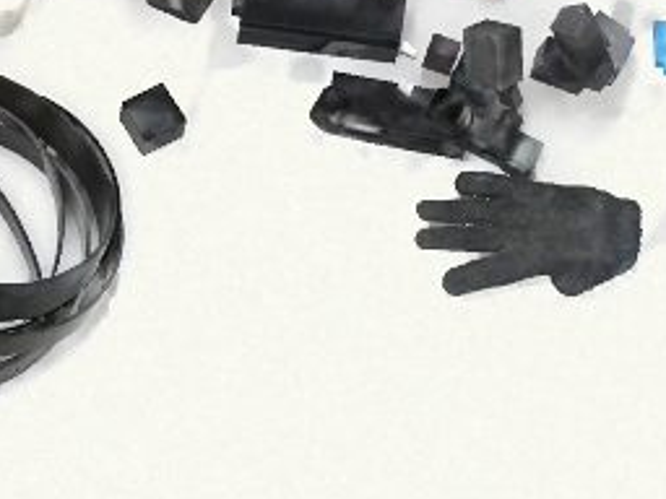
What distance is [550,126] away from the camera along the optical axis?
4479mm

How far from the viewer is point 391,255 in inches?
173.93

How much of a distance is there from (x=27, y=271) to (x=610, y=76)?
42.8cm

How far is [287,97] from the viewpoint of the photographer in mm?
4465

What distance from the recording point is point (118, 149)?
443.1 cm

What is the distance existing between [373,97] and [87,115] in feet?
0.66

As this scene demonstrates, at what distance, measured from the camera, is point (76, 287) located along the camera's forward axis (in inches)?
170.15

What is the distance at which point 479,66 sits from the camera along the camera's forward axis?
4.41 meters

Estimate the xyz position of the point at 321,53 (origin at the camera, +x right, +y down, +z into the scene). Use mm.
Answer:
(-8, -138, 4481)

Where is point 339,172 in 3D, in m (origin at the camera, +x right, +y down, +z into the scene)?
(0.005, -0.054, 4.443)

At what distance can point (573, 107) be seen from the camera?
14.723 feet

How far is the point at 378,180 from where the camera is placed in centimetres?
444.3

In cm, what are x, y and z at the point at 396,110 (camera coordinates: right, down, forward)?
(4.4, -9.7, 444.5)

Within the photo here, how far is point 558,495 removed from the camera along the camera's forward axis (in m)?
4.35
